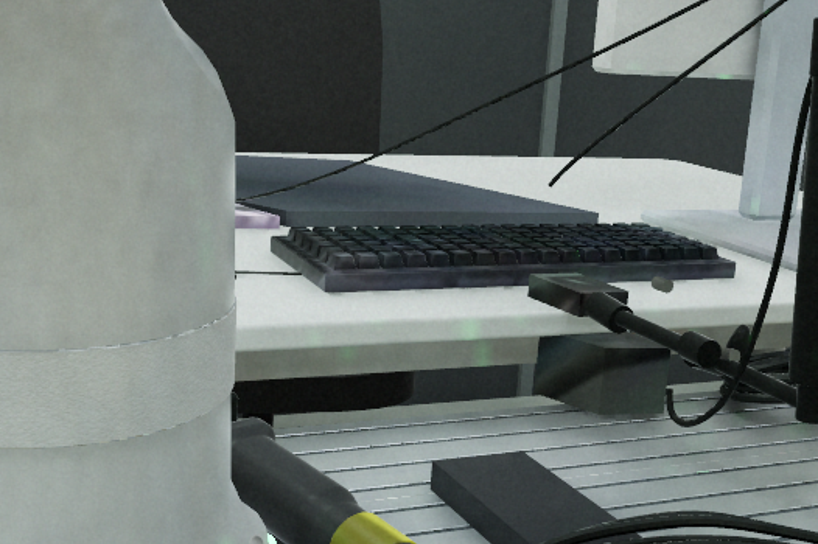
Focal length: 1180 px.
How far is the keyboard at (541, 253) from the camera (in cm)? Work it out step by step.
Physical span ≈ 35.9 cm
Edge pixels: (283, 261), (716, 248)
Span in pixels = sqrt((716 - 283)^2 + (261 - 248)^2) = 433 px
Depth = focal length * physical span / span in pixels = 1180 * 35.9 / 433 = 97.8 cm
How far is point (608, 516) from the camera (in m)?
0.619
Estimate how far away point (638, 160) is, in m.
1.751
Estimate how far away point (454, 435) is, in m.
0.771
